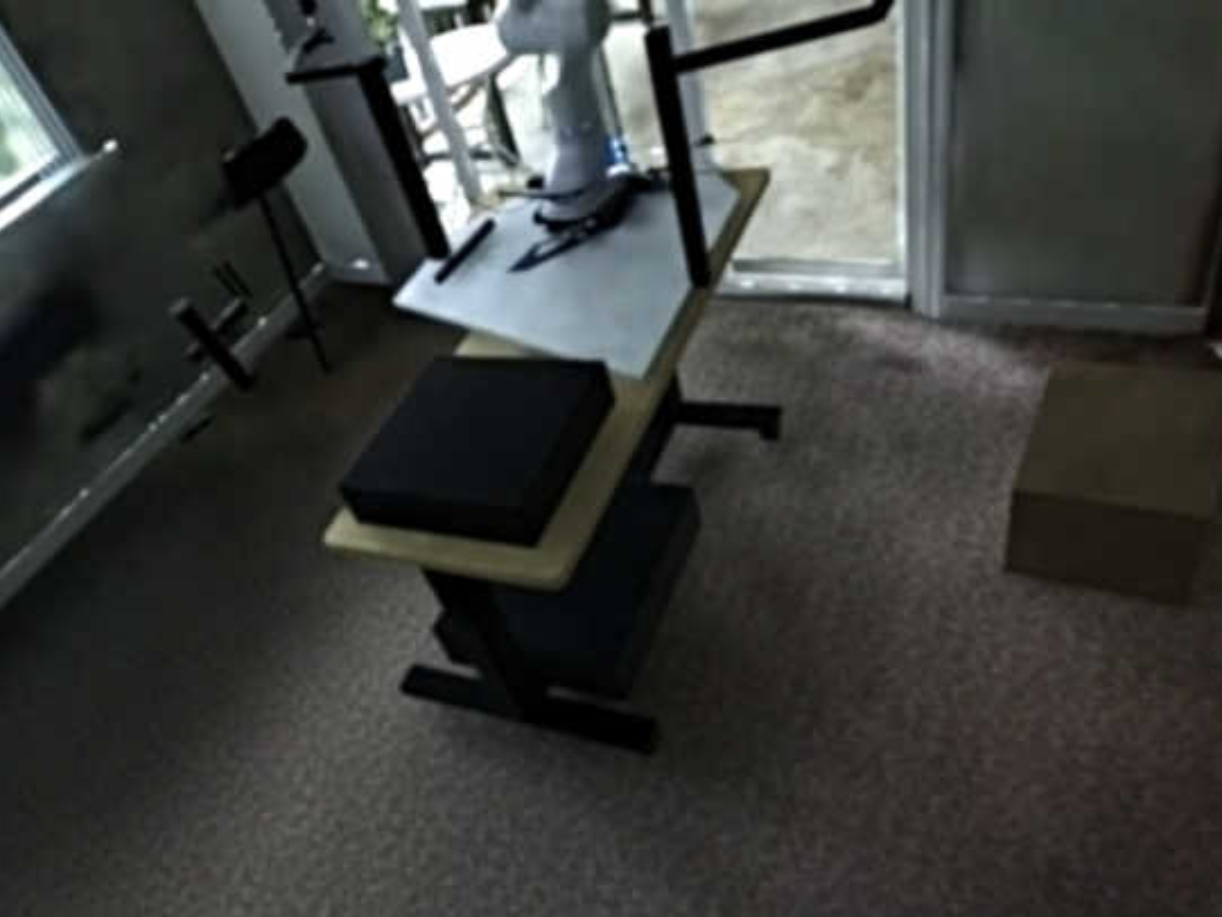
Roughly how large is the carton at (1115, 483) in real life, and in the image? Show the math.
Physical span ≈ 46.7 cm
Opposite edges: (1097, 589), (1137, 366)
Span in pixels = √((1137 - 1097)² + (589 - 366)²) = 227 px
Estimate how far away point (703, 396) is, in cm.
264.9
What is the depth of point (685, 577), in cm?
221.9
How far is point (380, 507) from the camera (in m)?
1.525
